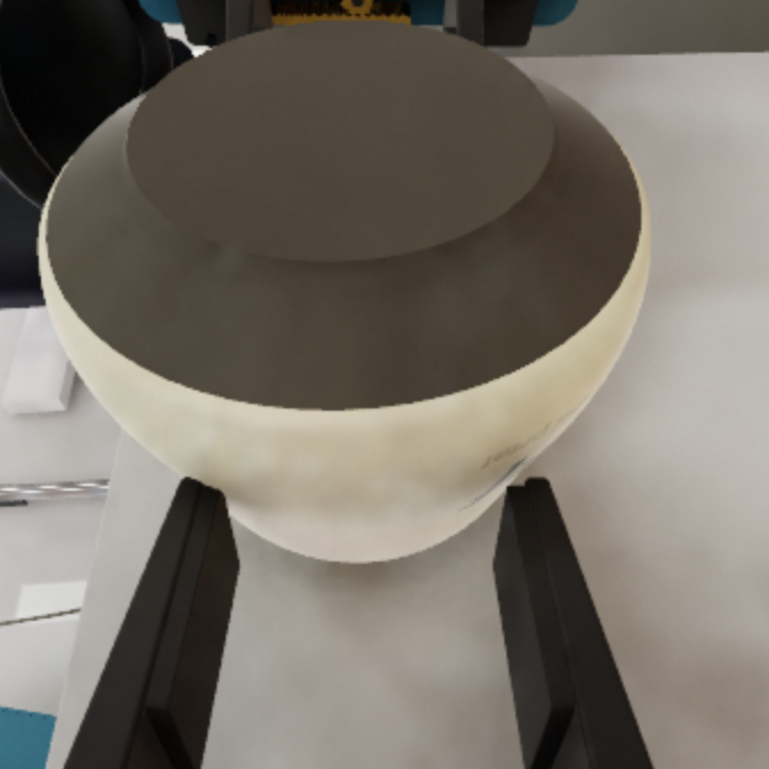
For a 20 cm opening, is the flower pot narrow enough?
Answer:
Yes.
